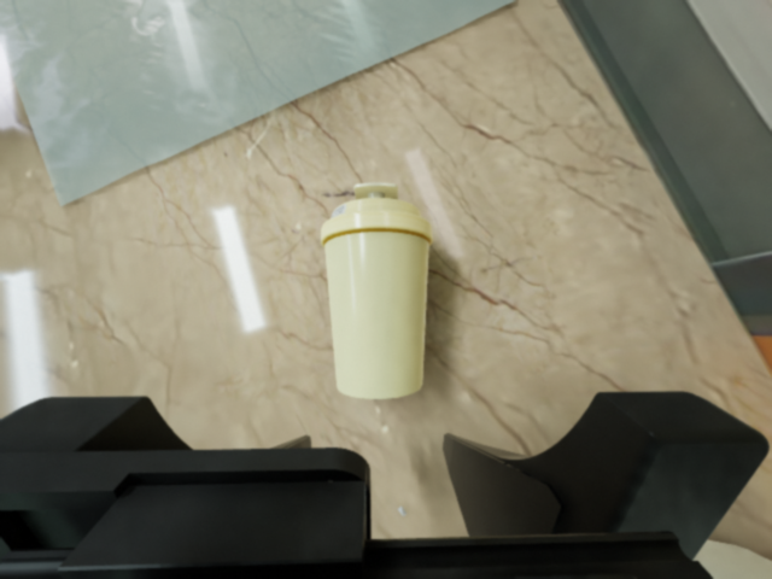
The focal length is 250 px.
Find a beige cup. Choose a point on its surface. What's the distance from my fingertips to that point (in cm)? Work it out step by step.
Where the fingertips would meet: at (377, 440), depth ≈ 14.1 cm
Beige cup: at (390, 302), depth ≈ 17.0 cm
Forward = object depth - fingertip depth = 17.0 - 14.1 = 2.9 cm
Right of the fingertips ≈ 0.7 cm
Down from the fingertips ≈ -7.6 cm
Distance = sqrt(forward^2 + right^2 + down^2) = sqrt(2.9^2 + 0.7^2 + (-7.6)^2) = 8.2 cm
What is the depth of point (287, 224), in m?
0.261
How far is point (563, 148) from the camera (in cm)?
28.1
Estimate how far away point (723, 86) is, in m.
0.208
